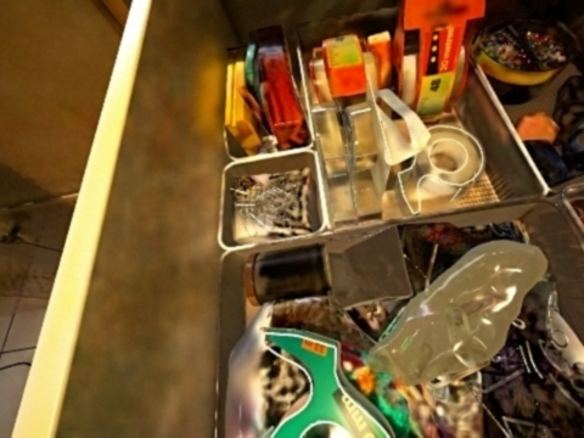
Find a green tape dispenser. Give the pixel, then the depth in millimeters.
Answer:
(316, 353), 121 millimeters

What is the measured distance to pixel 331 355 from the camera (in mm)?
119

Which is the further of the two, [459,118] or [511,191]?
[459,118]

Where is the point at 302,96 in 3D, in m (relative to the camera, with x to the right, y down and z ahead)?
(0.016, -0.142, 0.287)

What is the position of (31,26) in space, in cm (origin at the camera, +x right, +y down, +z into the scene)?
(-16.5, -12.5, 18.8)

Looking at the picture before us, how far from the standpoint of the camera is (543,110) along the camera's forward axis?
205mm

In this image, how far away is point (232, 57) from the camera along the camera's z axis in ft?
0.864

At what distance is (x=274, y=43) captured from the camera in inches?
9.46

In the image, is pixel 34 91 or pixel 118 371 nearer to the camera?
pixel 118 371

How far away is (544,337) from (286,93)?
25.1cm

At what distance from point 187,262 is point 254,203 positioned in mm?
76

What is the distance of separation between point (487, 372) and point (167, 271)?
0.613ft

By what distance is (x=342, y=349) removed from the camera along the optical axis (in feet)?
0.442

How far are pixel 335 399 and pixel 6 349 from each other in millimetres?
1546

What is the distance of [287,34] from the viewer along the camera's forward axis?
322mm

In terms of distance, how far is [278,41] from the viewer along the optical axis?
24.1 centimetres

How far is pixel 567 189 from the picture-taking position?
5.28 inches

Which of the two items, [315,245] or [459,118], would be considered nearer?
[315,245]
